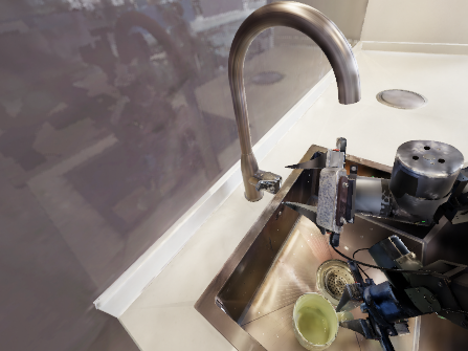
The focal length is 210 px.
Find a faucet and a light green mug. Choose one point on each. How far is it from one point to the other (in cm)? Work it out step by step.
Faucet: pixel (342, 55), depth ≈ 20.3 cm
Light green mug: pixel (311, 306), depth ≈ 49.0 cm
Gap in the image plane ≈ 46.5 cm
Depth gap = 49.0 - 20.3 = 28.7 cm
Total distance = sqrt(gap in the image plane^2 + depth gap^2) = sqrt(46.5^2 + 28.7^2) = 54.6 cm
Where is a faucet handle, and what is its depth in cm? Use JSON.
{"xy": [268, 184], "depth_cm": 38.5}
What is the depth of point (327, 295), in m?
0.517
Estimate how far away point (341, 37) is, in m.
0.201
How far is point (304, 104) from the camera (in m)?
0.764
